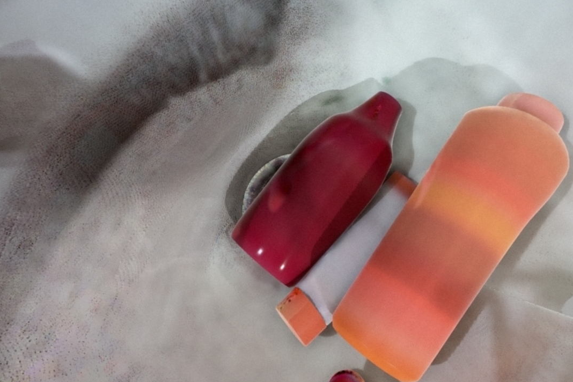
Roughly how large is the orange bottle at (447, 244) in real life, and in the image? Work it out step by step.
Physical span ≈ 21.2 cm
Endpoints: (370, 361), (545, 99)
Span in pixels = √((545 - 370)² + (361 - 99)²) = 315 px
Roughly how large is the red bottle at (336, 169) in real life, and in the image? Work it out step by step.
Physical span ≈ 17.8 cm
Endpoints: (258, 263), (395, 99)
Span in pixels = √((395 - 258)² + (263 - 99)²) = 214 px
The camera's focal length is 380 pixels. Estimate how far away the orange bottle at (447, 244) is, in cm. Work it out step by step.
Depth = focal length × physical span / span in pixels = 380 × 21.2 / 315 = 25.6 cm
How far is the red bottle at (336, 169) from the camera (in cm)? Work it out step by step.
Depth = focal length × physical span / span in pixels = 380 × 17.8 / 214 = 31.6 cm
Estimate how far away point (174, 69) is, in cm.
22.1
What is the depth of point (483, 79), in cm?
31.7
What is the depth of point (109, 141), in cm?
22.0
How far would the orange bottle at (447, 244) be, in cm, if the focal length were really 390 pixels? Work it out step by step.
Depth = focal length × physical span / span in pixels = 390 × 21.2 / 315 = 26.2 cm
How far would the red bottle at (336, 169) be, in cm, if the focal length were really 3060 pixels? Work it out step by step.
Depth = focal length × physical span / span in pixels = 3060 × 17.8 / 214 = 254.5 cm
